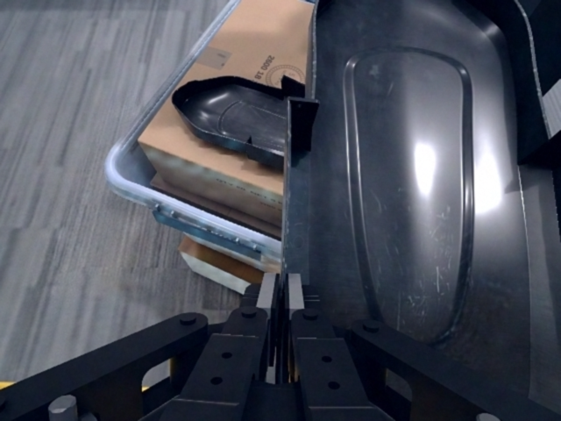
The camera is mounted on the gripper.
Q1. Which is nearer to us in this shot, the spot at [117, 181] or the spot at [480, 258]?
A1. The spot at [480, 258]

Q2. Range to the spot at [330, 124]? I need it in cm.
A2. About 20.5 centimeters

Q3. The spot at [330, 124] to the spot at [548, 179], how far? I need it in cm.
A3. About 11.8 centimeters

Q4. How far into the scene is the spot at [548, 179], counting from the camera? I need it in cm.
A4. About 18.4 centimeters

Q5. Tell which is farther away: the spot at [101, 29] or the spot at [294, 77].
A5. The spot at [101, 29]

